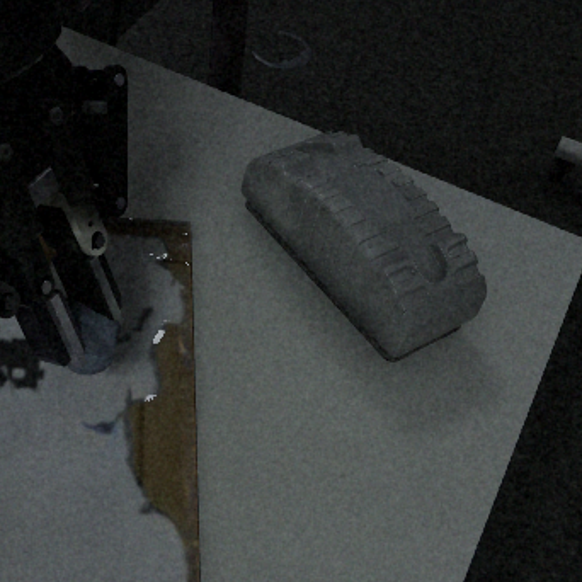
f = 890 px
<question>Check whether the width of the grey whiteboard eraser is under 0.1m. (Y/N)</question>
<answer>Y</answer>
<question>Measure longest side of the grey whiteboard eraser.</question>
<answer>0.134m</answer>
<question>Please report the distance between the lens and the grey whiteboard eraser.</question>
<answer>0.459m</answer>
